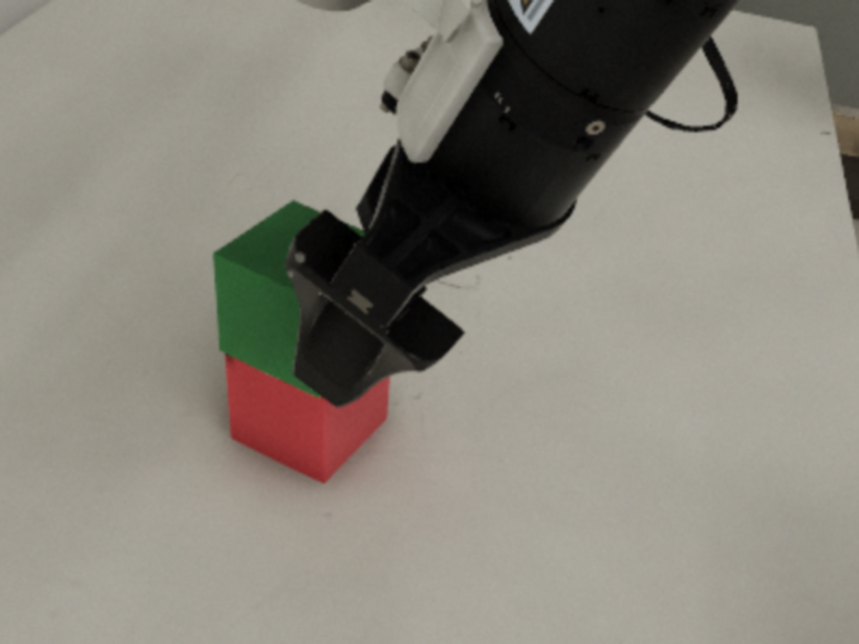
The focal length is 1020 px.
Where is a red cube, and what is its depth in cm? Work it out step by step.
Position in the image: (287, 439)
Opposite edges: (230, 412), (373, 432)
Apparent span = √((373 − 230)² + (432 − 412)²) = 144 px
Actual span ≈ 6.3 cm
Depth = focal length × actual span ÷ apparent span = 1020 × 6.3 ÷ 144 = 44.6 cm
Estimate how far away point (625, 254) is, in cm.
61.8
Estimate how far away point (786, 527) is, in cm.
46.6
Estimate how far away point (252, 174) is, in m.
0.618
